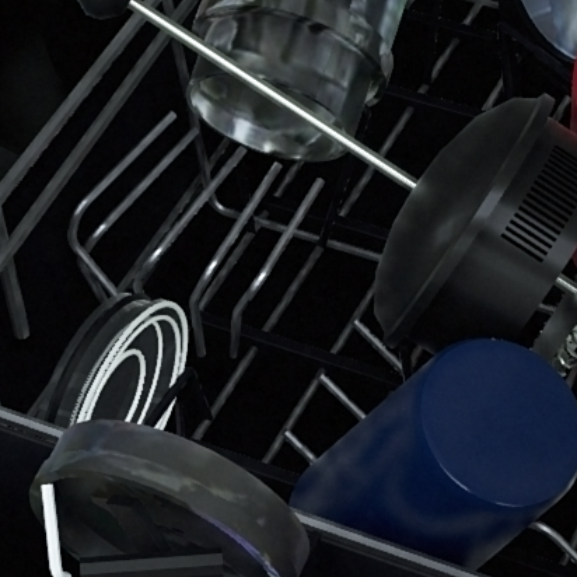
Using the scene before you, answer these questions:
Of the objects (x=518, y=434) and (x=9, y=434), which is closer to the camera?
(x=518, y=434)

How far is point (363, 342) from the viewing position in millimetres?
1032

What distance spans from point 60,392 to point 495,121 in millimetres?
183

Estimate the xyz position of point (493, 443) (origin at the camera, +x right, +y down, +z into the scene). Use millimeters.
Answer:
(64, 49, 766)

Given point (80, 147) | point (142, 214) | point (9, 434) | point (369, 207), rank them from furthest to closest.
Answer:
point (369, 207)
point (142, 214)
point (80, 147)
point (9, 434)

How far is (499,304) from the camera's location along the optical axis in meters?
0.795

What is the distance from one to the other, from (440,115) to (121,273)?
0.166 meters

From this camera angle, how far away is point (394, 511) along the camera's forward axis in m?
0.787

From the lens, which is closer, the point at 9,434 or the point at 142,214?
the point at 9,434

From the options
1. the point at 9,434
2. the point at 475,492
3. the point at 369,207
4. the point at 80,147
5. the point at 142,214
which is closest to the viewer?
the point at 475,492

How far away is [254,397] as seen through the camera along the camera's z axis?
101.6 centimetres

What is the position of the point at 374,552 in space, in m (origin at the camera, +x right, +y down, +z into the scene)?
(0.028, 0.085, 0.788)

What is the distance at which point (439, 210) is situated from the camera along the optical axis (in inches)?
31.27

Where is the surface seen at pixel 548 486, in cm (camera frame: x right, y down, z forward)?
(8.2, 6.2, 76.6)

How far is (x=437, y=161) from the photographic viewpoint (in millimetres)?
820

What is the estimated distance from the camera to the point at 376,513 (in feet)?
2.611

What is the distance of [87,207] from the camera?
3.097 ft

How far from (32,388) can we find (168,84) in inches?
5.32

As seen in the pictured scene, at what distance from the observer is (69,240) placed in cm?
92.7

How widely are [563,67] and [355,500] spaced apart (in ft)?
0.757

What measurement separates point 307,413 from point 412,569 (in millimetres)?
242

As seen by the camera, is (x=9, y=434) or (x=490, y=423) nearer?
(x=490, y=423)

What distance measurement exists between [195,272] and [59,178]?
18.1 centimetres
